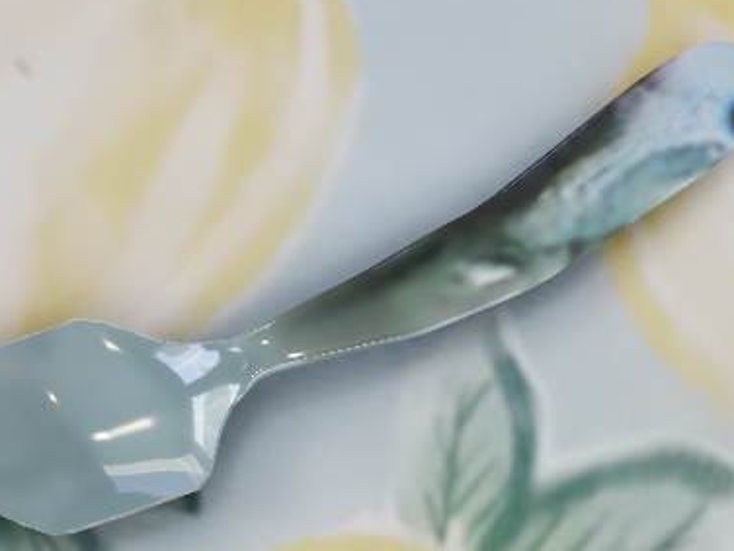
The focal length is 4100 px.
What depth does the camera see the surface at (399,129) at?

Somewhere near 62.0 centimeters.

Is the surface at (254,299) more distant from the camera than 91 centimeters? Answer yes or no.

No.

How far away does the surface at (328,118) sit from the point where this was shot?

Roughly 62.0 centimeters.

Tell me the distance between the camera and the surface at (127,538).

60.2 centimeters from the camera.

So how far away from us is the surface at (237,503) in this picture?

60.4 centimeters.

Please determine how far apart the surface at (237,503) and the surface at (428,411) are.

I'd say 3.1 centimeters.

